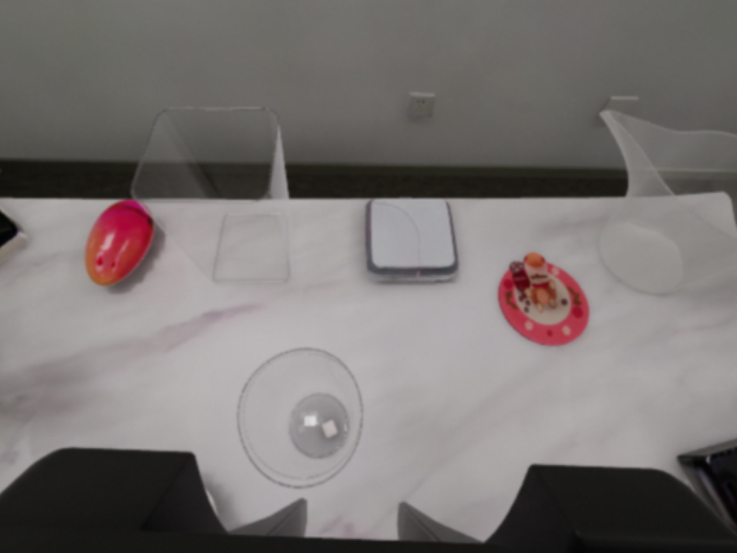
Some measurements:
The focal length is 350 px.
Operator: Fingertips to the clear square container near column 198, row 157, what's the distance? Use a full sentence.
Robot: Distance from the claw tips to the clear square container is estimated at 39.1 cm.
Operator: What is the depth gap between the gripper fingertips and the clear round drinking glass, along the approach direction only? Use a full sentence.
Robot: Along the gripper's pointing direction, the clear round drinking glass lies ahead of the fingertips by 20.7 cm.
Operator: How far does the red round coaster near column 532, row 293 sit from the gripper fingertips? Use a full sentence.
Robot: The red round coaster lies roughly 38.4 cm from the fingertips.
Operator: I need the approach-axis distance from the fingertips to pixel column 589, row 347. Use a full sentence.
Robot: In the gripper's forward direction, the gap from the tips to pixel column 589, row 347 measures 27.1 cm.
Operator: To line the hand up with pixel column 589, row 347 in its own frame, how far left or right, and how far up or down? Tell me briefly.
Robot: The gripper should go 27.5 cm right and 7.5 cm down.
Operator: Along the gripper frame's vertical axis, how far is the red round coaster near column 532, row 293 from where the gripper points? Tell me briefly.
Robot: Go 2.4 cm down.
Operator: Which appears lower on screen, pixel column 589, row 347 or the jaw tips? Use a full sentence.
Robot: The jaw tips are lower in the picture.
